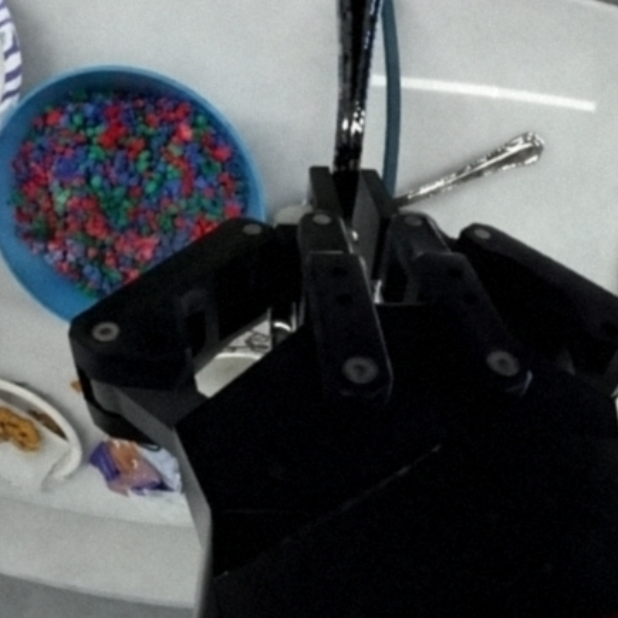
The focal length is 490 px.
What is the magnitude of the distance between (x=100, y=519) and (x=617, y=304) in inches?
23.88

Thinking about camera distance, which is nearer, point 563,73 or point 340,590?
point 340,590

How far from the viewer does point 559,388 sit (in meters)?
0.09

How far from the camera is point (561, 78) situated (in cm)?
29.9

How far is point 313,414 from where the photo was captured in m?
0.08

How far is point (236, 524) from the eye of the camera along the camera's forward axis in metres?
0.06

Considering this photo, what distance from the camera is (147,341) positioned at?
0.274 ft

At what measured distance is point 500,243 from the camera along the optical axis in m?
0.12

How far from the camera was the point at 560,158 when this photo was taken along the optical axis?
333 mm

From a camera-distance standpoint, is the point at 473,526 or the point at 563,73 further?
the point at 563,73

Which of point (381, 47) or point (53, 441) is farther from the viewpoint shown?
point (53, 441)

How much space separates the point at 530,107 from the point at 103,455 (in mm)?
486

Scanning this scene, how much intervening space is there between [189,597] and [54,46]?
54.5 centimetres

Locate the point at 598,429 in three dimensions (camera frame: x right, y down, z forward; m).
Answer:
(0.054, 0.024, 0.079)

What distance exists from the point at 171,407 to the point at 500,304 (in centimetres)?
9.4

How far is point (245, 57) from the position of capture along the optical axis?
27.8 centimetres

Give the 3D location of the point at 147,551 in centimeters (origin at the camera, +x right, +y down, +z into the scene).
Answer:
(-17.9, 29.6, 51.5)

